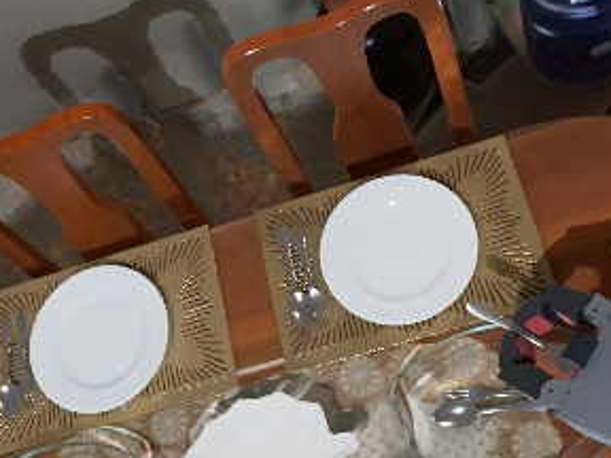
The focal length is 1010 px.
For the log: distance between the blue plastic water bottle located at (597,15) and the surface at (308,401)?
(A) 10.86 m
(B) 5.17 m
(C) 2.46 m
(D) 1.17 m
D
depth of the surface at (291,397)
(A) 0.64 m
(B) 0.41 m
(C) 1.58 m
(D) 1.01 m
C
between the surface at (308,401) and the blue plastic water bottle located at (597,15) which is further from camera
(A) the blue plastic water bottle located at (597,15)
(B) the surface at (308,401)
A
